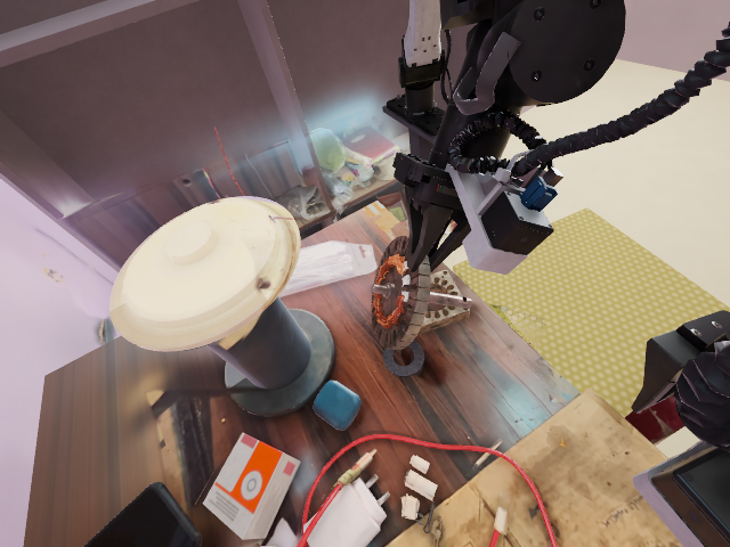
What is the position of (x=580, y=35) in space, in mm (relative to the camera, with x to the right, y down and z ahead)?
(108, -119, 162)

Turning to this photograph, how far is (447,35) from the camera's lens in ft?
1.95

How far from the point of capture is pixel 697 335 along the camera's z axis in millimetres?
190

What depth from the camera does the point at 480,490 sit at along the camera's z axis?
312mm

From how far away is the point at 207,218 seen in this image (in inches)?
12.08

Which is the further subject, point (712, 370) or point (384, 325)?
point (384, 325)

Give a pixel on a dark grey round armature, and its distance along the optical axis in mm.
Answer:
(400, 294), 333 mm

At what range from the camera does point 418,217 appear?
1.035 feet

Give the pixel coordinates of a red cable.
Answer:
(549,529)

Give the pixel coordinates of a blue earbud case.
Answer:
(343, 403)

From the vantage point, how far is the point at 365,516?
29.7 cm

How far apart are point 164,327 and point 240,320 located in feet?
0.20

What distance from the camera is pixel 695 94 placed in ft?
0.39

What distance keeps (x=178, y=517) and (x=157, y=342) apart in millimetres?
195

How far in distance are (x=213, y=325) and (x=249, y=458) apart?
0.16 meters

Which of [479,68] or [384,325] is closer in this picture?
[479,68]

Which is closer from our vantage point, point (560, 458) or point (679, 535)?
point (679, 535)

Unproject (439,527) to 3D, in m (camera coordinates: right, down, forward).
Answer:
(0.068, 0.231, 0.294)

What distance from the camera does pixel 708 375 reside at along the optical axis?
0.06 m

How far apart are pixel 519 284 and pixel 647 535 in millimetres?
554

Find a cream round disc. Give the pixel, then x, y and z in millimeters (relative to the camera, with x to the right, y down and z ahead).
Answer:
(189,280), at (-140, 6, 259)
